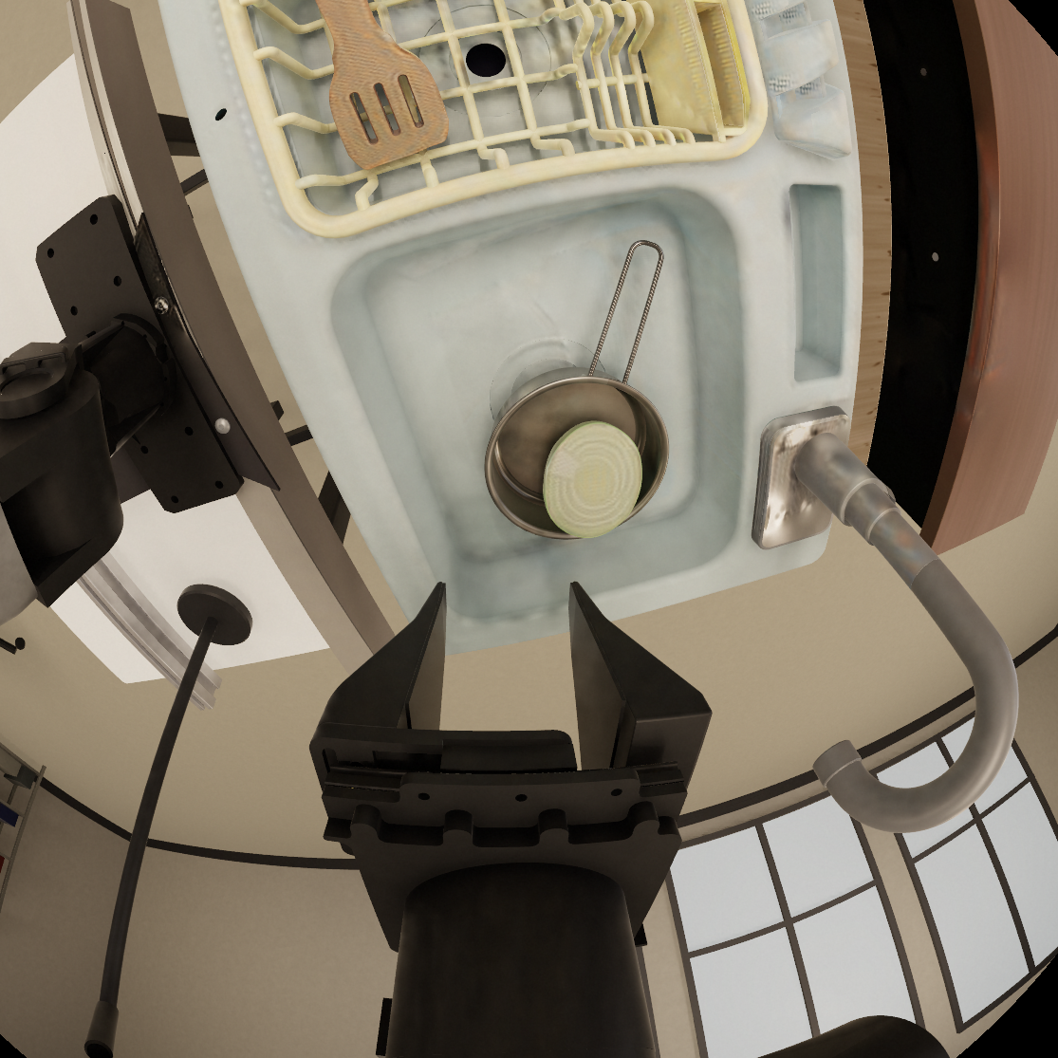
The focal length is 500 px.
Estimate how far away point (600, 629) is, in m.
0.146
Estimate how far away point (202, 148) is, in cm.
12.9
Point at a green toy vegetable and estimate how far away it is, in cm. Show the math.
Position in the image: (594, 466)
Edges: (578, 537), (606, 423)
Size in pixels = √((606 − 578)² + (537 − 423)²) = 117 px
Physical size ≈ 6.3 cm
Depth = focal length × physical size ÷ size in pixels = 500 × 6.3 ÷ 117 = 26.9 cm
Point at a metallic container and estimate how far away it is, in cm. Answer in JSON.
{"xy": [504, 465], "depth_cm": 28.6}
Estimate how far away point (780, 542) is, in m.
0.250
